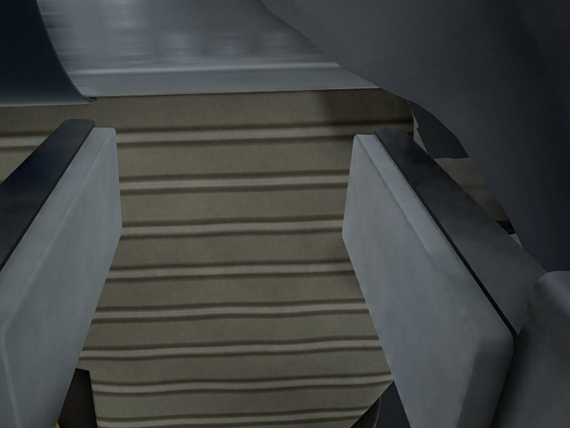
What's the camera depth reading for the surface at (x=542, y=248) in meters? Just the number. 0.092
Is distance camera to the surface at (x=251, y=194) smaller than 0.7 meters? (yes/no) yes
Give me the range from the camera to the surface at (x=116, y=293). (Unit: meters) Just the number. 0.303
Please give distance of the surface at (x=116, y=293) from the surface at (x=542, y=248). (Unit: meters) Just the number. 0.250
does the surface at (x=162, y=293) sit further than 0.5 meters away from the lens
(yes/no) no
